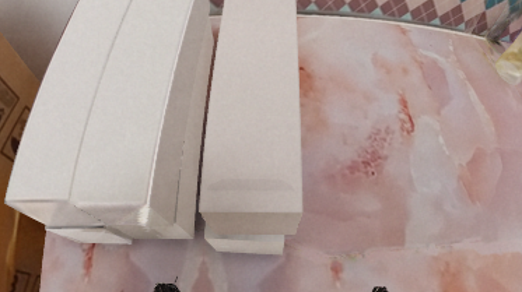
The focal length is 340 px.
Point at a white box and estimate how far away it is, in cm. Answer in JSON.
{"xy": [263, 23], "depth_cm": 16.2}
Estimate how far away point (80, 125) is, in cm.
14.1
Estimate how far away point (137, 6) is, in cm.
16.6
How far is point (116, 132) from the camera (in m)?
0.139
